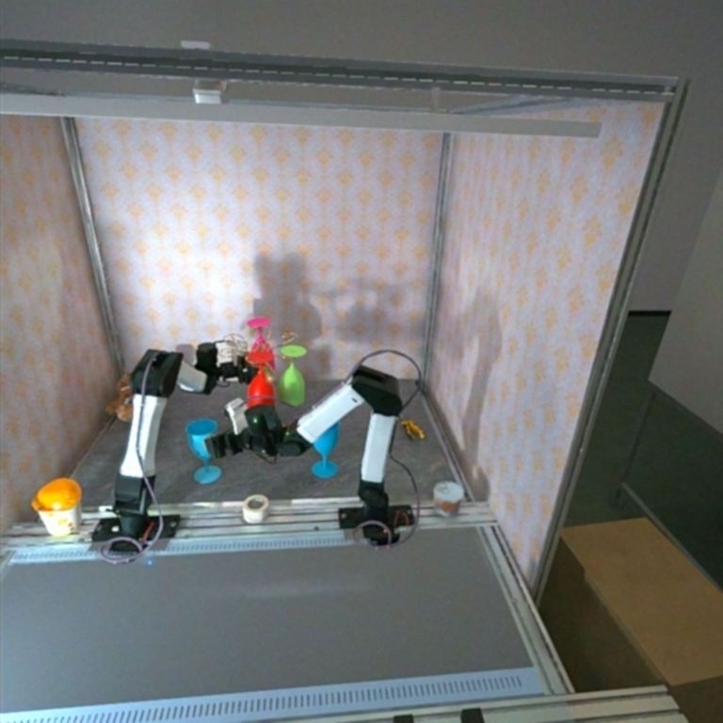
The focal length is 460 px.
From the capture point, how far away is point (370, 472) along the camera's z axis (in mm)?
1137

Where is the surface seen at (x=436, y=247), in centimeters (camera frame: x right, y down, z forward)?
(27.4, -41.9, 169.9)

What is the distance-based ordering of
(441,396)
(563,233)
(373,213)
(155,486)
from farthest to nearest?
(441,396)
(373,213)
(155,486)
(563,233)

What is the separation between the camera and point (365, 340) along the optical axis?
187.6cm

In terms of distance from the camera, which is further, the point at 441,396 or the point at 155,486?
the point at 441,396

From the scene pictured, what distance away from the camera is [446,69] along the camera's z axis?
23.40 inches

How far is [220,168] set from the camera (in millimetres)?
1550

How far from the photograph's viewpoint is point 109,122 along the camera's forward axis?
1.46 metres

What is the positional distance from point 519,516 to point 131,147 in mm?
1592

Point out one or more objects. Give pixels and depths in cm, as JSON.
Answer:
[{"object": "container", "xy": [64, 522], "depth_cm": 113.1}, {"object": "short cylinder", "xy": [447, 508], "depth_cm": 122.7}, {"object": "green wine glass", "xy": [288, 392], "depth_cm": 138.7}, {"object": "light blue wine glass", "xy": [204, 428], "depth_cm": 134.2}]

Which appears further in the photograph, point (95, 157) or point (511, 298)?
point (95, 157)

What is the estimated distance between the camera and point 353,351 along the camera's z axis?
1.89 meters

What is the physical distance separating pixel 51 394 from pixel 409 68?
4.341 ft

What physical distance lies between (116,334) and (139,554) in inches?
36.96

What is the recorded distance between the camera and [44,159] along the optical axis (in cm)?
133.9

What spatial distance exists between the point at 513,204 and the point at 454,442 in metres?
0.83

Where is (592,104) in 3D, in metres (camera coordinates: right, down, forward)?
(0.367, -0.409, 0.738)

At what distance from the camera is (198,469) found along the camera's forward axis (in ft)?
4.55
